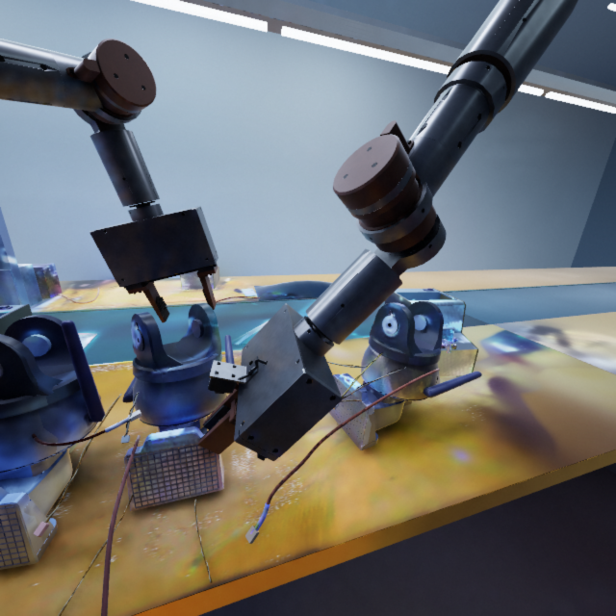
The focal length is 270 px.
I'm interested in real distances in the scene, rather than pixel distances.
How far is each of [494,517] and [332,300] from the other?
127.7cm

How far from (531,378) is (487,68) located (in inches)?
23.04

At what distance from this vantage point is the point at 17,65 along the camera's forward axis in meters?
0.237

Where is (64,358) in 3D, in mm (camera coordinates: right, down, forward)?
(-283, 59, 318)

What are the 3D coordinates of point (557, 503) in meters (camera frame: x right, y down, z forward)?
(0.977, 0.766, 1.066)

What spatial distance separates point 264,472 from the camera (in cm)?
33.7

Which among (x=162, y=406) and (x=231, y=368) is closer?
(x=231, y=368)

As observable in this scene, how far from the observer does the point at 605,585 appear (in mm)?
828

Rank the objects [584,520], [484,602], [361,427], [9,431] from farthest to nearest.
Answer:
[584,520] > [484,602] > [361,427] > [9,431]

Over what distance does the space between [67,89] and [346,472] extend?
512 mm

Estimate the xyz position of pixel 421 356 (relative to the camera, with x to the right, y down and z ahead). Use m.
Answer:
(0.153, 0.066, 0.369)

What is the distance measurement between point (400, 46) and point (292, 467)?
1354mm

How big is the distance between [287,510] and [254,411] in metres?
0.154

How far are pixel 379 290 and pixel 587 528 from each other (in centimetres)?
144.8

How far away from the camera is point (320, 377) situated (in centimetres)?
21.8

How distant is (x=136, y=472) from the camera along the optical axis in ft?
0.913

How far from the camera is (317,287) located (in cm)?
111.4

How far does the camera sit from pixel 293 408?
0.703 ft

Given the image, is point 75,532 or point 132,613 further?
point 75,532

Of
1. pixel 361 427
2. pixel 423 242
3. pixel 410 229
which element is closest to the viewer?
pixel 410 229

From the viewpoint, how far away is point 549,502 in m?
1.068

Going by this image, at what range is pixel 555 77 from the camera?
1.202 m

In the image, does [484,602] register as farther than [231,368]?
Yes
